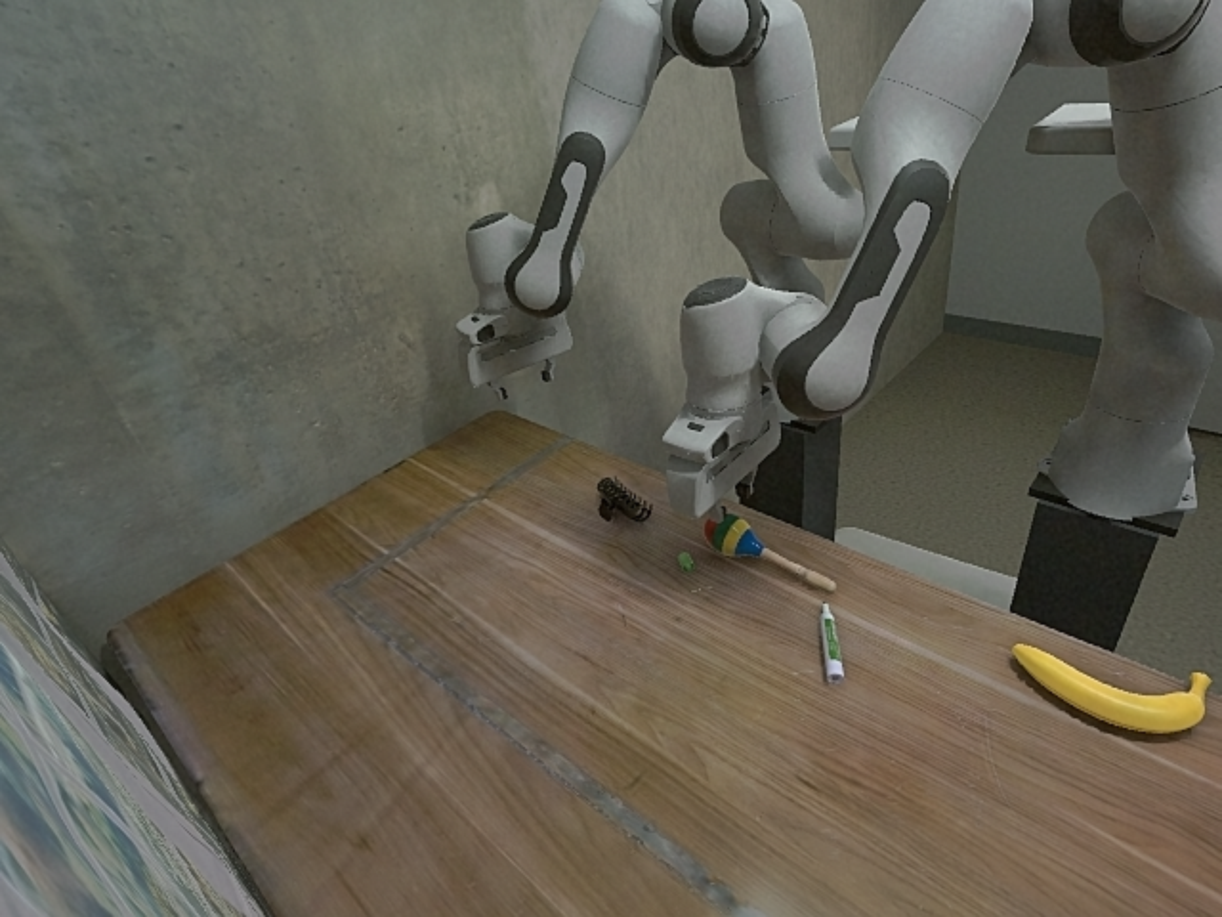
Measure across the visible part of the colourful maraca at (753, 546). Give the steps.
Real size: about 18.8 cm
Opposite edges: (704, 522), (835, 588)
Size in the image = sqrt((835 - 704)^2 + (588 - 522)^2) = 147 px
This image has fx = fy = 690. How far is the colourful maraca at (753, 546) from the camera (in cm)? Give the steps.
Distance from the camera = focal length * real size / size in the image = 690 * 18.8 / 147 = 88.2 cm
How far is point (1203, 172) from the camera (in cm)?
68.0
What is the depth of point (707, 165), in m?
1.724
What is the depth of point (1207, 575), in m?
1.896
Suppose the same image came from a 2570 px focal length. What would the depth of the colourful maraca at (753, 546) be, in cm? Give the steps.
Distance from the camera = focal length * real size / size in the image = 2570 * 18.8 / 147 = 328.7 cm
